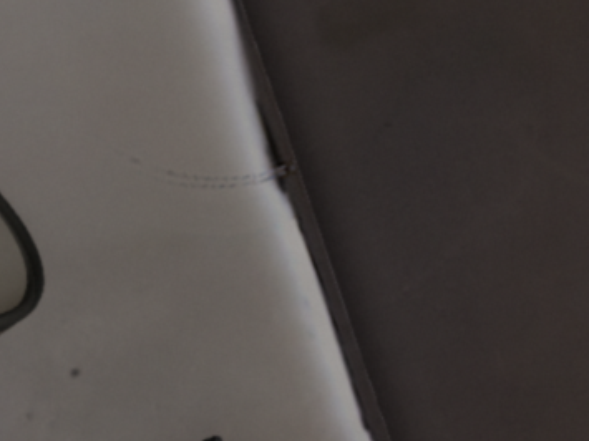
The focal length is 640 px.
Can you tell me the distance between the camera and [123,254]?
0.178 metres

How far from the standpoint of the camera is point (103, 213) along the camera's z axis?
0.584 feet

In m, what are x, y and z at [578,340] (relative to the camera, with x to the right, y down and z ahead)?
(0.092, 0.039, 0.193)

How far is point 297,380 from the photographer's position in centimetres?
17.9

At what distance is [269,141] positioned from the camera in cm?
17.9

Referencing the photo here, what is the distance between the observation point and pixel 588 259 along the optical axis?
0.635ft

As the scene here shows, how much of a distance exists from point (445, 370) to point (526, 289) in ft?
0.121

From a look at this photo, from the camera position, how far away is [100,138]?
0.584ft

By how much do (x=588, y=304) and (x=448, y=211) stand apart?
0.185 ft

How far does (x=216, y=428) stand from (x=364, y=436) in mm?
41

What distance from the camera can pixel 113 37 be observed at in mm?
178

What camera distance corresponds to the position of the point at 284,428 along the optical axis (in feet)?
0.588

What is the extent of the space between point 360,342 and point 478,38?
0.100 meters

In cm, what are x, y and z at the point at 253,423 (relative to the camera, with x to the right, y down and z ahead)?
(-1.1, 5.7, 17.9)

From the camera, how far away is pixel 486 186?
193 millimetres

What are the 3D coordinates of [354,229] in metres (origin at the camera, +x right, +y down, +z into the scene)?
(0.018, 0.003, 0.191)

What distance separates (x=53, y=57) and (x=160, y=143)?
0.033 m

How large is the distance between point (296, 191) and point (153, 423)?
0.074m
